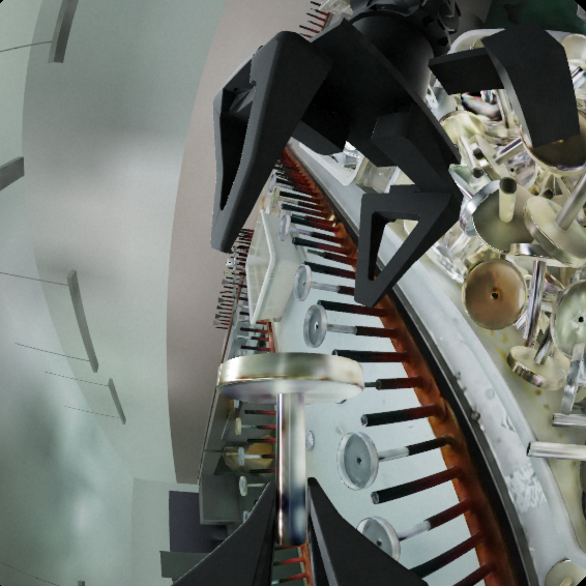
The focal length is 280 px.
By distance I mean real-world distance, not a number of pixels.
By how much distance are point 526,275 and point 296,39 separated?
0.334 metres

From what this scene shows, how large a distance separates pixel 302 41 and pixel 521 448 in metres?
0.413

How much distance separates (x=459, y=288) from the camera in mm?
295

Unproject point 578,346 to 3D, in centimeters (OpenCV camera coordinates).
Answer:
(23.1, 4.3, 14.2)

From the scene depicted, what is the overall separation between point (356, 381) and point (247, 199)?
0.077 meters

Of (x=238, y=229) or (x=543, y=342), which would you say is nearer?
(x=238, y=229)

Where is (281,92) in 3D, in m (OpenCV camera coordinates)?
(-0.003, -0.061, 0.071)

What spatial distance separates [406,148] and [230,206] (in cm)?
8.3

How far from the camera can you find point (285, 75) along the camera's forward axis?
0.068 m

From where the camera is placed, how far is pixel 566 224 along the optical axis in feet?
0.417

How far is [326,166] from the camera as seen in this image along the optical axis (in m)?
0.646

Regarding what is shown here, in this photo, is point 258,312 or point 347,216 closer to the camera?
point 347,216

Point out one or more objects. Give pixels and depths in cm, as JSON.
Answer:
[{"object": "peg rack", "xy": [444, 429], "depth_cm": 32.2}]

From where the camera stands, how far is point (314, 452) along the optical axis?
0.728 metres

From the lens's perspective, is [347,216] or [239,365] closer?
[239,365]

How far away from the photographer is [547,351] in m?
0.173

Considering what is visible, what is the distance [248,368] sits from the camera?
3.78 inches

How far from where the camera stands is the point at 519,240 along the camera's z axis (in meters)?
0.178
